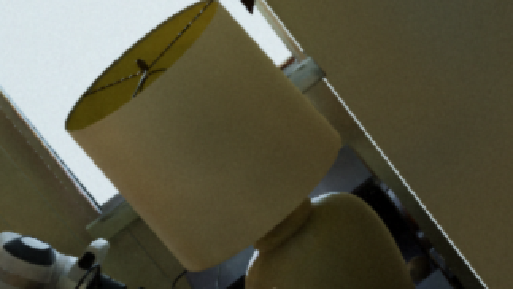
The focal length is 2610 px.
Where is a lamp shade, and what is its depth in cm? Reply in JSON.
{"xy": [218, 172], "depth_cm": 358.5}
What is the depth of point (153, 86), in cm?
354.5
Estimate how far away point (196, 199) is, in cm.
359.8
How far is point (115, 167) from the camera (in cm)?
361.7
